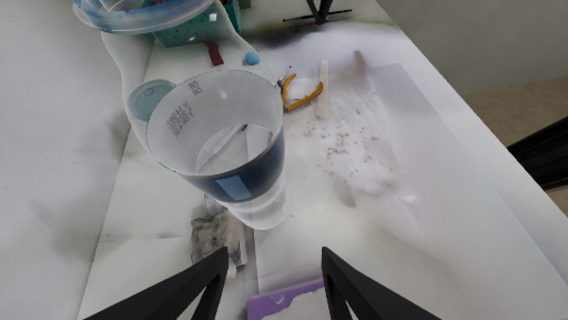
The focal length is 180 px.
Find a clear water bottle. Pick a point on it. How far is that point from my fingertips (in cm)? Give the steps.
Where the fingertips would meet: at (274, 255), depth ≈ 11.2 cm
Clear water bottle: at (190, 49), depth ≈ 4.4 cm
Ahead = object depth - fingertip depth = 4.4 - 11.2 = -6.8 cm
Right of the fingertips ≈ -1.7 cm
Down from the fingertips ≈ -8.6 cm
Total distance = sqrt(ahead^2 + right^2 + down^2) = sqrt((-6.8)^2 + (-1.7)^2 + (-8.6)^2) = 11.1 cm
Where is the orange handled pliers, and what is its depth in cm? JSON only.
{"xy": [307, 99], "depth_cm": 29.7}
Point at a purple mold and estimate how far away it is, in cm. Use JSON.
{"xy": [263, 309], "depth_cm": 16.6}
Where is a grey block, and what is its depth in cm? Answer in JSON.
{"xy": [242, 257], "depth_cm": 18.7}
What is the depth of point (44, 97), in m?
0.20
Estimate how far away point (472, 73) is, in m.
1.09
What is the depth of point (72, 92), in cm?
22.5
